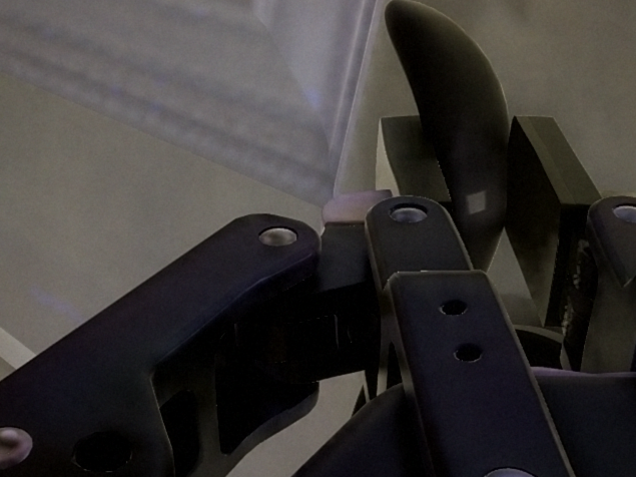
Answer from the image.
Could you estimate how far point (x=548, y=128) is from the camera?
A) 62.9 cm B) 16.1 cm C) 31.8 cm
B) 16.1 cm
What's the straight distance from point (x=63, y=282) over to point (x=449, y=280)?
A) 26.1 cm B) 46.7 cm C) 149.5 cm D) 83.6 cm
A) 26.1 cm
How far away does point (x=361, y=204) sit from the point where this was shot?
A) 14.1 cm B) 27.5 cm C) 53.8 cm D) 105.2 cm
A) 14.1 cm
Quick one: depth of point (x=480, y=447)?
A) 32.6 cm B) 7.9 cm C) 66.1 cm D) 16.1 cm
B) 7.9 cm
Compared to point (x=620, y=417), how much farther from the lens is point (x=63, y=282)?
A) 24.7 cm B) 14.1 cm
A) 24.7 cm
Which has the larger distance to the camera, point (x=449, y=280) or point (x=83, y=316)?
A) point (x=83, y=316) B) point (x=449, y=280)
A) point (x=83, y=316)
